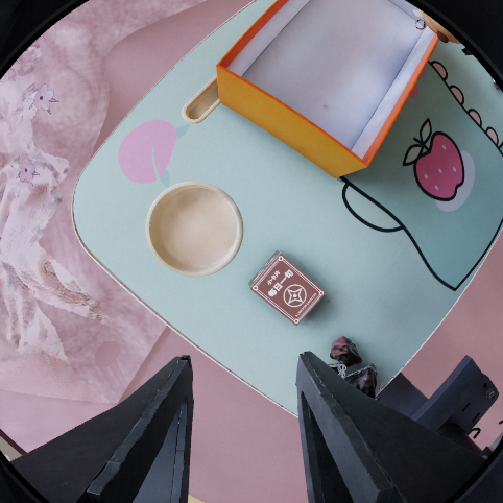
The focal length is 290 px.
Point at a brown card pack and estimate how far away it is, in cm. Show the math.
Location: (279, 287)
Edges: (261, 267), (311, 309)
Apparent size = √((311 − 261)² + (309 − 267)²) = 65 px
Actual size ≈ 5.7 cm
Depth = focal length × actual size / apparent size = 290 × 5.7 / 65 = 25.4 cm
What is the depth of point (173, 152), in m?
0.247
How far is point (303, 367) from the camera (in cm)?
8.3
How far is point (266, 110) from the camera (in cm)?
20.2
